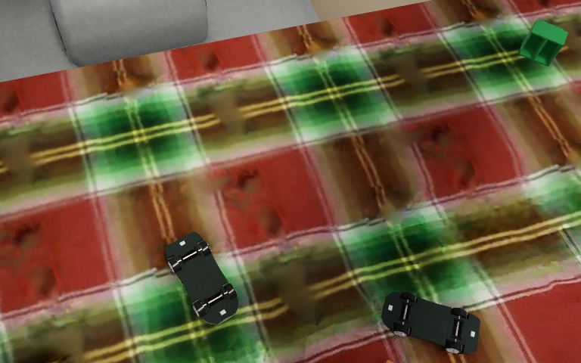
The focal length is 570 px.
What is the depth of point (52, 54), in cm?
79.9
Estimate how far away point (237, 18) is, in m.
0.86
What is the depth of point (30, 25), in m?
0.82
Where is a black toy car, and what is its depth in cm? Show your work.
Pixel: (396, 308)
Opposite edges: (382, 307), (478, 337)
Size in the image = √((478 − 382)² + (337 − 307)²) = 101 px
Real size ≈ 6.4 cm
Depth = focal length × real size ÷ size in the image = 570 × 6.4 ÷ 101 = 36.1 cm
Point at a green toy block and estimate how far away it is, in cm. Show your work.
Pixel: (546, 38)
Opposite edges: (535, 61), (551, 24)
Size in the image = √((551 − 535)² + (61 − 24)²) = 40 px
Real size ≈ 3.4 cm
Depth = focal length × real size ÷ size in the image = 570 × 3.4 ÷ 40 = 48.5 cm
